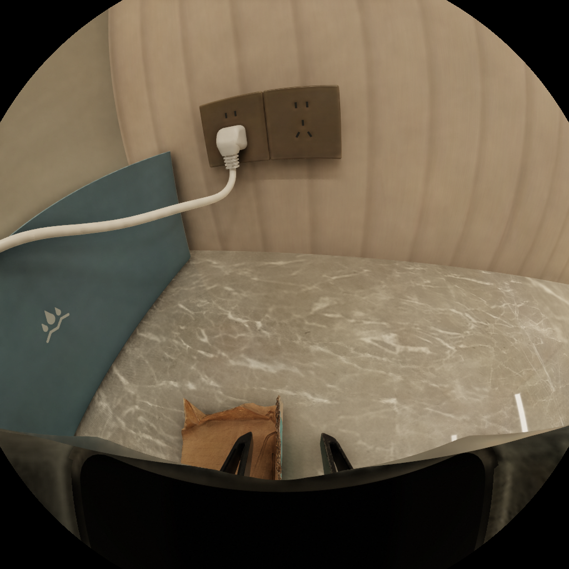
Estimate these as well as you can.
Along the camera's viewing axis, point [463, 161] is 7.4 in out.
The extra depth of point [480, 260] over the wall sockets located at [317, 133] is 1.9 in.
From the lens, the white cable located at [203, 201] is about 7.6 in away.
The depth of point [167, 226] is 11.2 in.
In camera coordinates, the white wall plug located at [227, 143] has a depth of 8.6 in.
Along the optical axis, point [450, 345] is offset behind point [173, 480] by 6.8 in.
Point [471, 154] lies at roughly 7.0 in from the camera.
